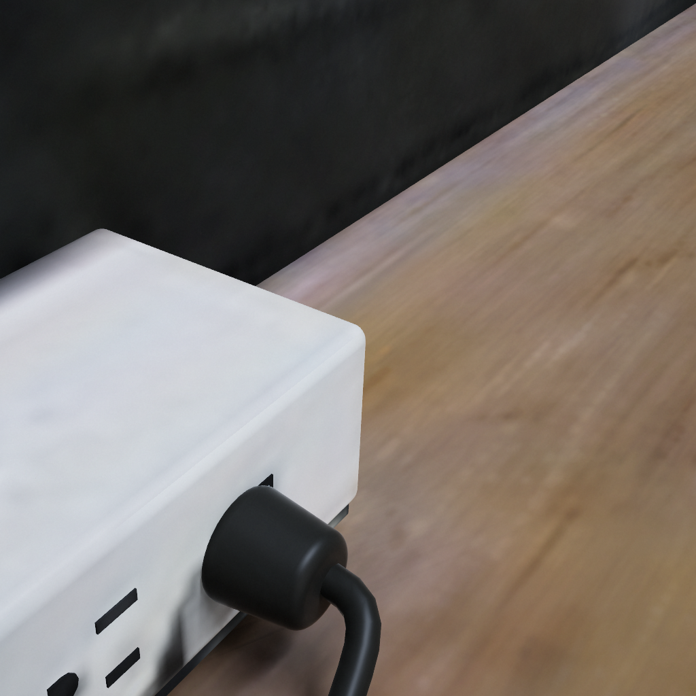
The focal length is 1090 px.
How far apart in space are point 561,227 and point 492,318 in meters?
0.063

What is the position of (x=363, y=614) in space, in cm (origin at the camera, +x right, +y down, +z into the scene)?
(0.3, 4.4, 18.1)

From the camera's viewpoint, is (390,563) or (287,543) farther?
(390,563)

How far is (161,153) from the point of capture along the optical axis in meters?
0.274

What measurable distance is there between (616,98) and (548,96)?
0.105ft

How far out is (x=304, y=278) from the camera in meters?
0.316

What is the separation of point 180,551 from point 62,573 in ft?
0.089

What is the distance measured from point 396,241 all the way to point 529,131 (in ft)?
0.350

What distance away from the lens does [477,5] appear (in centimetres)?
38.6

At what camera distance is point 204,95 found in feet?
0.912

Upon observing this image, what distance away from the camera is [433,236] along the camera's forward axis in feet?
1.122

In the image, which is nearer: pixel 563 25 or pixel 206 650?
pixel 206 650

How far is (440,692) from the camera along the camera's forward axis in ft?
0.653

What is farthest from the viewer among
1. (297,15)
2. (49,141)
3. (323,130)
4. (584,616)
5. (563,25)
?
(563,25)

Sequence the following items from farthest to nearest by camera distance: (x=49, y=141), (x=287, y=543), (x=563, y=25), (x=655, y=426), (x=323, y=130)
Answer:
(x=563, y=25), (x=323, y=130), (x=655, y=426), (x=49, y=141), (x=287, y=543)

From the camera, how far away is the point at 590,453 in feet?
0.847

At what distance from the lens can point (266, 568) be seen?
0.181m

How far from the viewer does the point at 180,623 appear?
186mm

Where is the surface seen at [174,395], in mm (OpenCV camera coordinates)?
(-30, 8, 188)

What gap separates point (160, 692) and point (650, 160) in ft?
0.930

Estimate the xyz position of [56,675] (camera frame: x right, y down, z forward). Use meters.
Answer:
(-0.043, 0.048, 0.160)

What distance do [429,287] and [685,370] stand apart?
7.5cm

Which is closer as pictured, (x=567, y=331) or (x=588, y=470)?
(x=588, y=470)
